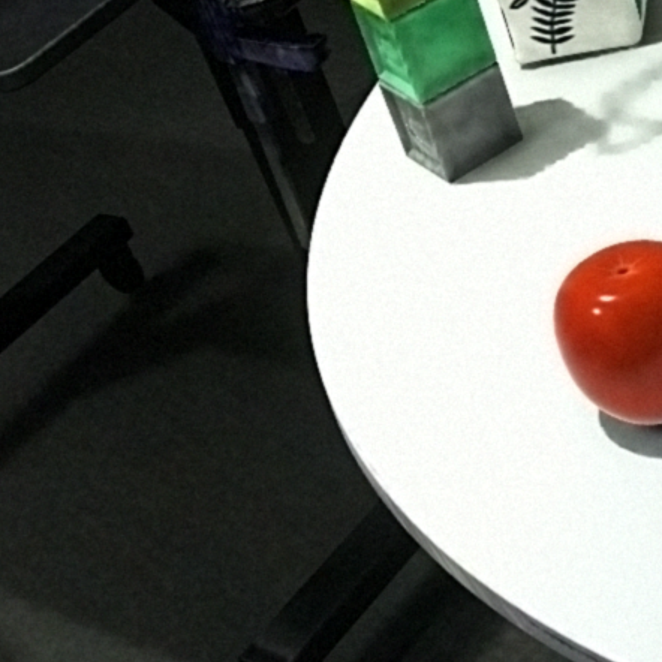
The direct distance between the grey cube at 438,135 and the point at 138,629 works out to 44.1 inches.
Measured point to point, the red toy food at 644,364 and the point at 18,518 are 63.3 inches apart.
As the crow flies, the point at 300,463 to the point at 346,140 is 41.8 inches.
The grey cube at 438,135 is farther from the camera than the red toy food at 644,364 by 10.0 inches.
The estimated depth of the point at 300,463 from the camera is 84.1 inches.
The range from the camera to the point at 346,140 is 43.9 inches.
